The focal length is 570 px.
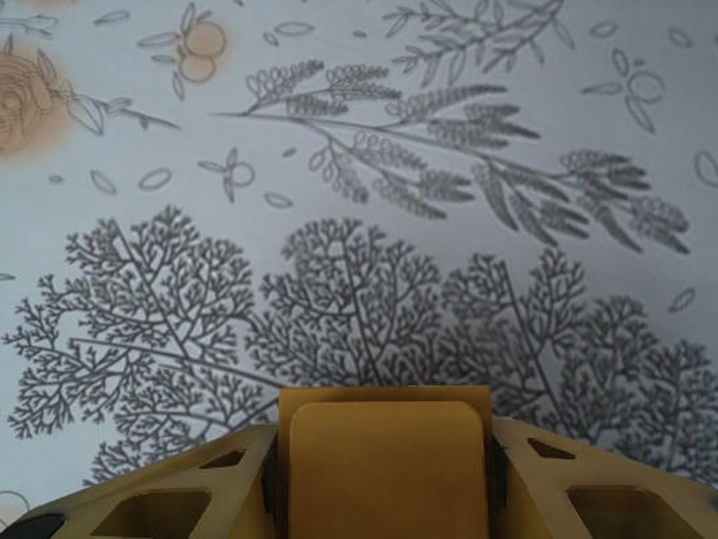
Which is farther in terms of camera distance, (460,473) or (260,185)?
(260,185)

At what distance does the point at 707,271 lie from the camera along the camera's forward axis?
12.7cm

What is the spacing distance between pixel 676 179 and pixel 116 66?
13.7 cm

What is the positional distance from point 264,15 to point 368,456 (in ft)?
0.37

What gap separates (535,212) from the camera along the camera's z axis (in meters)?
0.13

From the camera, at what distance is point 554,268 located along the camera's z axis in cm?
12.8

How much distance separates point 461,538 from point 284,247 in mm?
75

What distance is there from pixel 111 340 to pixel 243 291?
0.102 feet

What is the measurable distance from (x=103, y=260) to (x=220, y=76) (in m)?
0.05

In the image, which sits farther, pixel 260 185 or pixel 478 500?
pixel 260 185

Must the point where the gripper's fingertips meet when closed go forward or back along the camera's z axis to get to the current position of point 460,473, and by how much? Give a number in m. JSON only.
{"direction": "back", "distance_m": 0.017}

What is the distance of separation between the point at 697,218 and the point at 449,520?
0.10 metres

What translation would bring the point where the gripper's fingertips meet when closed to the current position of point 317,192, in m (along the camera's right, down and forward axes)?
(-0.014, -0.048, 0.039)

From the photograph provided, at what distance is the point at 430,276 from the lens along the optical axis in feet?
0.42

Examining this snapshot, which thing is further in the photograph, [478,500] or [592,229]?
[592,229]

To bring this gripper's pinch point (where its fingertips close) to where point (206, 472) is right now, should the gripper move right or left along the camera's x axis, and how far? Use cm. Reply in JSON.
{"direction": "left", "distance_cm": 2.4}

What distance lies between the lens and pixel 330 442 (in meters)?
0.08

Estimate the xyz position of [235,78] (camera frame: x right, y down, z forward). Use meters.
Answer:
(-0.030, -0.047, 0.139)

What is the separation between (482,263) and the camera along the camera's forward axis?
0.421 ft

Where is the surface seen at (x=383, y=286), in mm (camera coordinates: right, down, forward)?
(5, 4, 128)

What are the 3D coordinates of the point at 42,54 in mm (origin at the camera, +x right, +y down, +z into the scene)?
(-79, -54, 141)

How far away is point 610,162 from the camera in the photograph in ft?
0.44

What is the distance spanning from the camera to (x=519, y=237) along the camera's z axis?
0.424 feet

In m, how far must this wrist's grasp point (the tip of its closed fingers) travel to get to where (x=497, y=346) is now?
0.04

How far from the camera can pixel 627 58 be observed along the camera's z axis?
0.14 meters
